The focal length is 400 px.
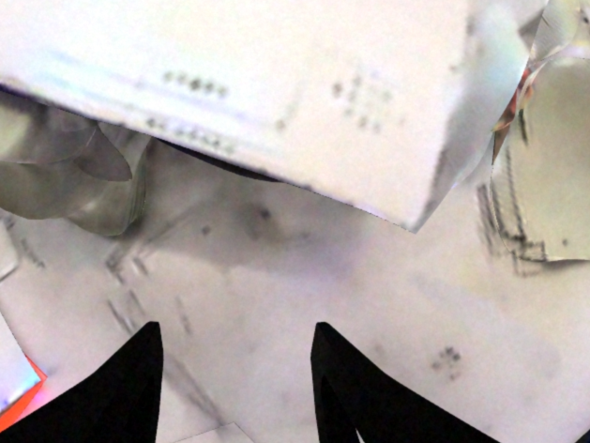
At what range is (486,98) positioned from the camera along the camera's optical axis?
0.482 ft

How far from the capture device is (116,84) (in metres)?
0.121

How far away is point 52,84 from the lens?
0.379 feet

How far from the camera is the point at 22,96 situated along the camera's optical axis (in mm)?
112

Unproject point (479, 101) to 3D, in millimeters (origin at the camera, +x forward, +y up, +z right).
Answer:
(146, 47, 76)

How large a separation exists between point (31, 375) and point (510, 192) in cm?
36.9

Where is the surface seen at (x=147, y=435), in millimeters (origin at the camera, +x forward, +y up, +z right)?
(82, -52, -34)

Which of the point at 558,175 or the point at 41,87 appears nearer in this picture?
the point at 41,87

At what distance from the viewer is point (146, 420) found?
8.5 centimetres

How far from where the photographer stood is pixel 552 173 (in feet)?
0.830

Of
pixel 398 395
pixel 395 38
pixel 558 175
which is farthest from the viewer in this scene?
pixel 558 175

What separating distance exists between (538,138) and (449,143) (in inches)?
6.53

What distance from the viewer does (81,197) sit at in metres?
0.164

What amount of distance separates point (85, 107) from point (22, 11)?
0.054 metres

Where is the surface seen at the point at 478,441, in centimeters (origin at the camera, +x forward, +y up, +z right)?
(5.1, -3.3, 2.9)

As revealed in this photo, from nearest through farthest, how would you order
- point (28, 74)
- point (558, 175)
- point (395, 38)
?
point (28, 74), point (395, 38), point (558, 175)

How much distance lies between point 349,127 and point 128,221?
6.29 inches

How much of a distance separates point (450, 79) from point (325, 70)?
2.04 inches

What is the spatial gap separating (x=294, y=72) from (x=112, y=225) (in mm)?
146

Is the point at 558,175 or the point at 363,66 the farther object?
the point at 558,175

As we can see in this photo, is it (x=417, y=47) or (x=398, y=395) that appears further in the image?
(x=417, y=47)

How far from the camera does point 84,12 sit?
0.388ft

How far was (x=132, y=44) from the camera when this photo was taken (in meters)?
0.122
